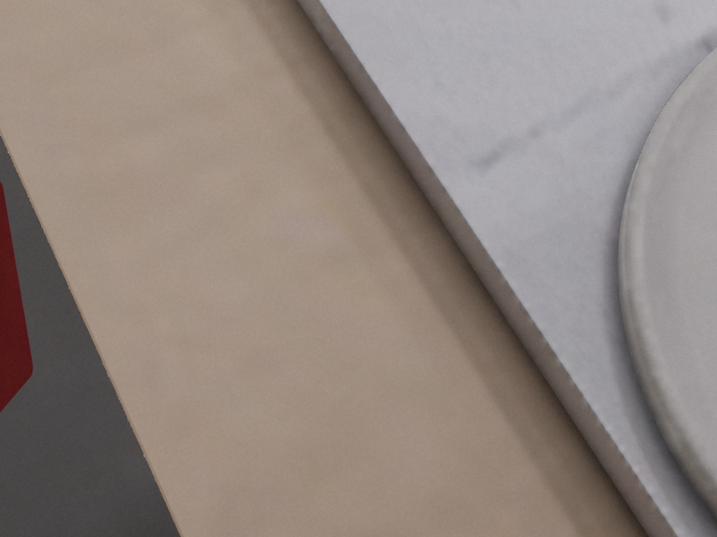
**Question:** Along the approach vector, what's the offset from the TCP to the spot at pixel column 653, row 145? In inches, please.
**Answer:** roughly 6.6in

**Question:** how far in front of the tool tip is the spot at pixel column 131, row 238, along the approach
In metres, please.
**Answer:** roughly 0.173m

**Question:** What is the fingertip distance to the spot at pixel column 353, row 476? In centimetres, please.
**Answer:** roughly 16.7cm

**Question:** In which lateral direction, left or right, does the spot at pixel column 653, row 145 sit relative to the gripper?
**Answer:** right

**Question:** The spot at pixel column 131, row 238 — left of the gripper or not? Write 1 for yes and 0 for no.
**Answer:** 1

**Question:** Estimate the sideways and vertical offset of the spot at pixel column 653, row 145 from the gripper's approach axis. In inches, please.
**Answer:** right 2.4in; down 1.2in

